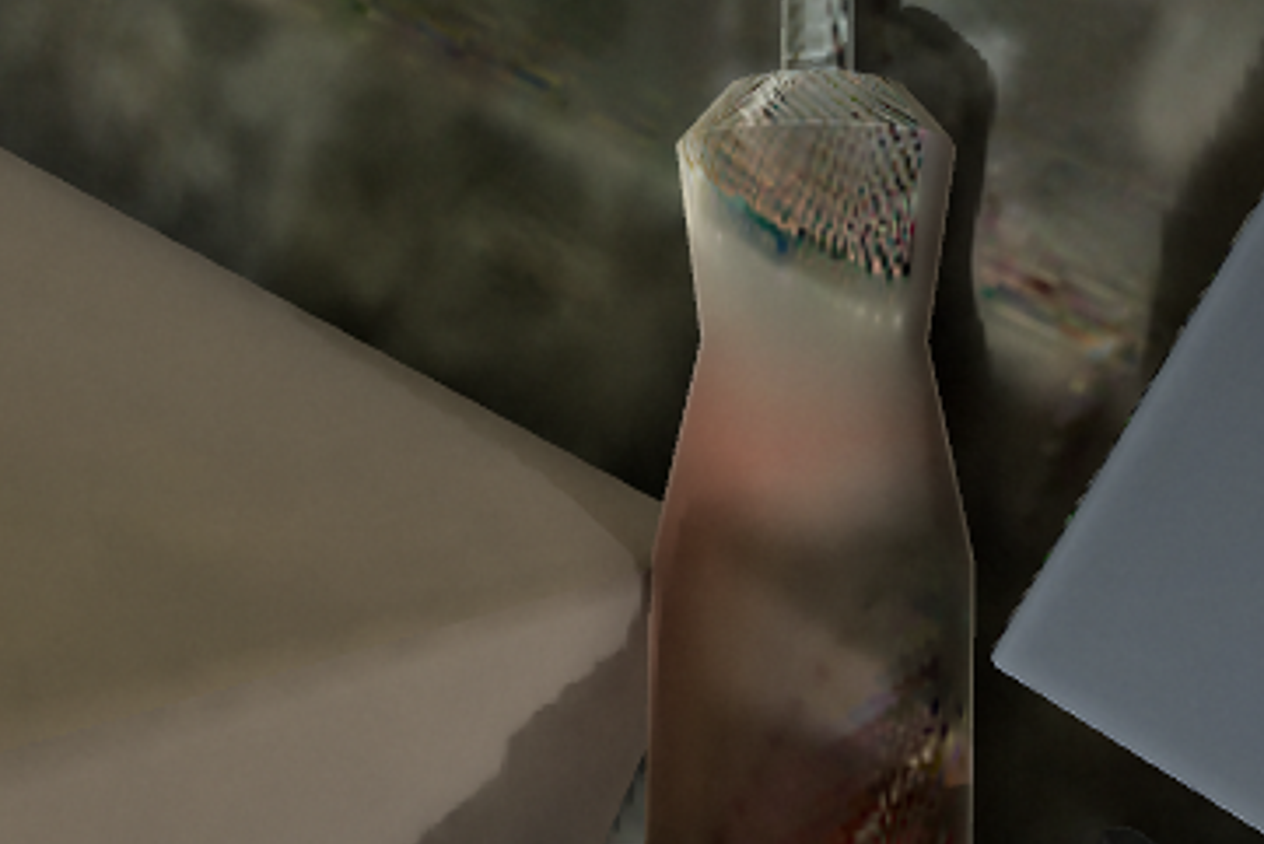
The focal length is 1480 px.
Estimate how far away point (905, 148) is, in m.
0.11
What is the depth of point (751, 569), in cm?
10.7
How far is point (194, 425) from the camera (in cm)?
10.0
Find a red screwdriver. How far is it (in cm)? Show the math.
Pixel: (789, 614)
Edges: (666, 492), (959, 497)
Apparent size = √((959 - 666)² + (497 - 492)²) = 293 px
Real size ≈ 2.3 cm
Depth = focal length × real size / apparent size = 1480 × 2.3 / 293 = 11.6 cm
